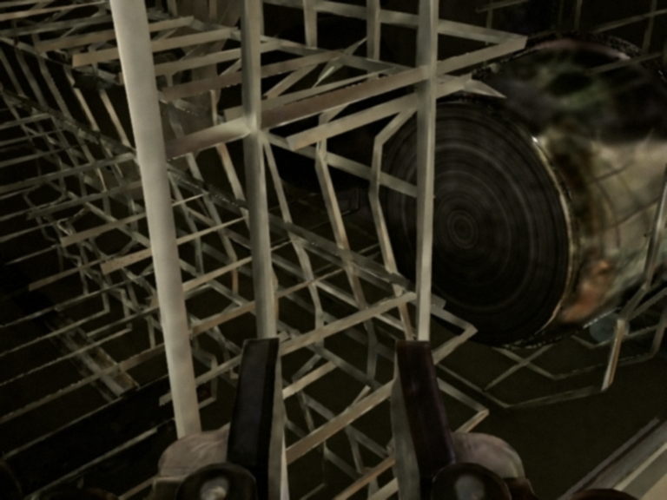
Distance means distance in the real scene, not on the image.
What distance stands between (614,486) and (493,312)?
0.167 metres

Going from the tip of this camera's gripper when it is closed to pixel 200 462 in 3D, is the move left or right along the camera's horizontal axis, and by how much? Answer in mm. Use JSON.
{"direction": "left", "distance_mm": 23}

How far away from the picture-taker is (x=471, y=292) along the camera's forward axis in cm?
57.9

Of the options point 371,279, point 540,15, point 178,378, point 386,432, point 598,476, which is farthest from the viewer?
point 540,15

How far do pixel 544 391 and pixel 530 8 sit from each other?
35.7 cm

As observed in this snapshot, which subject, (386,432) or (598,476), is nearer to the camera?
(598,476)

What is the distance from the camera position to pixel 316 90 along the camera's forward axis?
281mm

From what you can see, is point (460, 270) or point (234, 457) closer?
point (234, 457)

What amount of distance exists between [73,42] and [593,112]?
33.9cm

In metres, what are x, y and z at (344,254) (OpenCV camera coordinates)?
(0.005, 0.002, 0.343)

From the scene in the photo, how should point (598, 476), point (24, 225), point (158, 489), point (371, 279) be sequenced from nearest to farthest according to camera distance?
point (158, 489) → point (371, 279) → point (598, 476) → point (24, 225)

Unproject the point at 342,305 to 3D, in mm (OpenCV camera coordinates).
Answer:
(9, 54, 718)

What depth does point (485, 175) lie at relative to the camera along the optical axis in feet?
1.740

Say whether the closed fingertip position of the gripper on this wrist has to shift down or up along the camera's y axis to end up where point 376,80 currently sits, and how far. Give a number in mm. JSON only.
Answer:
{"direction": "up", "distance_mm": 76}

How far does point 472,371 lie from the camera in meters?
0.663

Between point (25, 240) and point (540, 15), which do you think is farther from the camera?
point (25, 240)

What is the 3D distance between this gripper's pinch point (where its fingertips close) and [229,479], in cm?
4.7

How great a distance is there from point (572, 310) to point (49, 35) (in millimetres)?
415

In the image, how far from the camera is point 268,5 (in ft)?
2.927

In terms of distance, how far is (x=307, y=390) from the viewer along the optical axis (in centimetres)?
64.0

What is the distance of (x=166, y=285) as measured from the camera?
18.1 centimetres

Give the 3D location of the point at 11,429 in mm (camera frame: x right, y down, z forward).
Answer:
(-259, 144, 598)

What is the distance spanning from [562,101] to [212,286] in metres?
0.268

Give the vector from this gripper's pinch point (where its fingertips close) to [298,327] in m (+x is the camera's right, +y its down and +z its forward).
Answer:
(-0.035, 0.049, 0.568)

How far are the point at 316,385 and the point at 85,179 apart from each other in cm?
26.0

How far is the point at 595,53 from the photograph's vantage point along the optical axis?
1.871ft

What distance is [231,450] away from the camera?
0.124 metres
